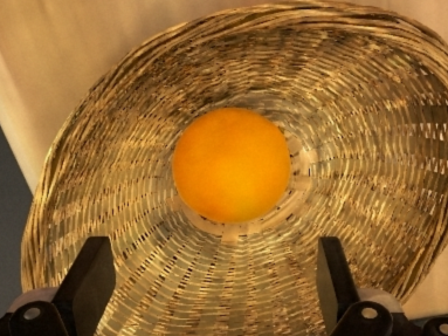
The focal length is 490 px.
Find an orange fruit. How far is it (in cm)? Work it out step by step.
Pixel: (234, 185)
Edges: (172, 165), (291, 165)
Span in the image = 291 - 172 = 119 px
True span ≈ 5.6 cm
Distance = focal length × true span / span in the image = 490 × 5.6 / 119 = 23.1 cm
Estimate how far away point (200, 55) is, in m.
0.216
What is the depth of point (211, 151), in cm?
21.7
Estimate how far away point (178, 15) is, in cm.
24.2
